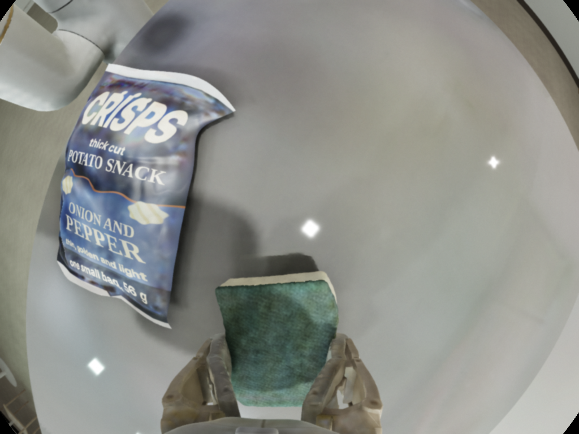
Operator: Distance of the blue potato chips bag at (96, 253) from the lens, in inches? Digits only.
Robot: 6.1
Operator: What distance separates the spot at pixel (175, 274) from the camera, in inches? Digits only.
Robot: 7.5
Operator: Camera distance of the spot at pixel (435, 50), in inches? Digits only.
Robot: 7.4
